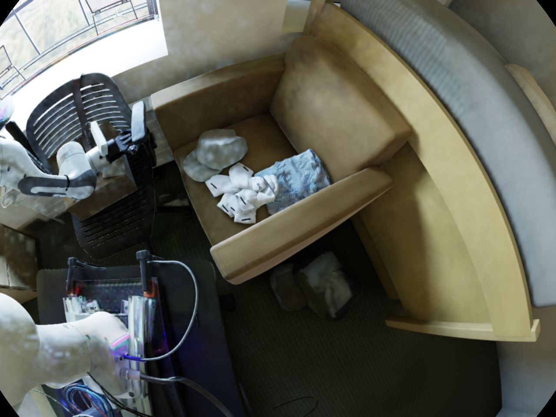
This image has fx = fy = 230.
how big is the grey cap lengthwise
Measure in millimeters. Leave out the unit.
256
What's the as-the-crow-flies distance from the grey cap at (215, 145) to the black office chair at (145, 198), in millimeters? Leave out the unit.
363
